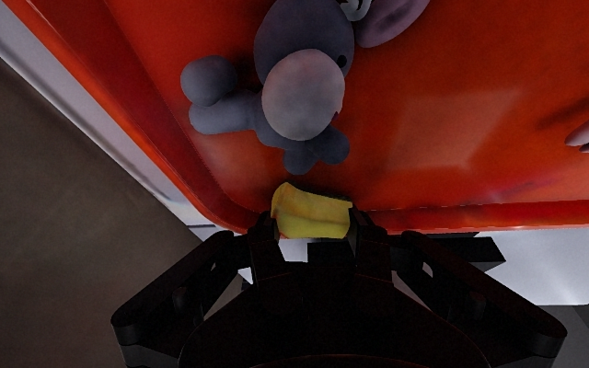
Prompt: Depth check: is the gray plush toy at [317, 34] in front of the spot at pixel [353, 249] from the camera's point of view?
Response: yep

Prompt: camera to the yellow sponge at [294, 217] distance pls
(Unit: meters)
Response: The yellow sponge at [294, 217] sits about 0.130 meters away.

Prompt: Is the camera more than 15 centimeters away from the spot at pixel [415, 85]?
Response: nope

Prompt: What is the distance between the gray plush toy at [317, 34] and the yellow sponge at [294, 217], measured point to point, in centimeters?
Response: About 9.8 centimeters apart.

